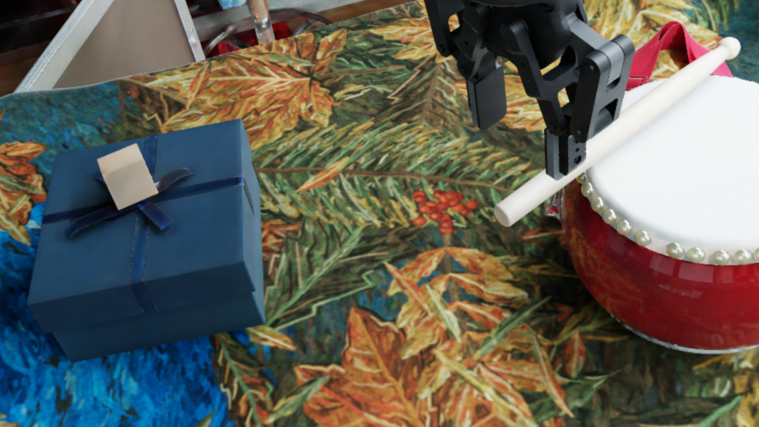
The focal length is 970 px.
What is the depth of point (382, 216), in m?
0.766
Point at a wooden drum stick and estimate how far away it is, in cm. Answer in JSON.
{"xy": [545, 182], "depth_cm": 59.2}
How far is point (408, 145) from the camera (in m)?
0.821
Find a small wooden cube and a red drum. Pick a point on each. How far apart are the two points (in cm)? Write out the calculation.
Small wooden cube: at (127, 175), depth ~ 68.7 cm
Red drum: at (738, 230), depth ~ 56.5 cm
Gap in the image plane ~ 39.1 cm
Depth gap = 68.7 - 56.5 = 12.2 cm
Straight-line distance = sqrt(gap in the image plane**2 + depth gap**2) = sqrt(39.1**2 + 12.2**2) = 41.0 cm
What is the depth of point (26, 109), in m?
0.911
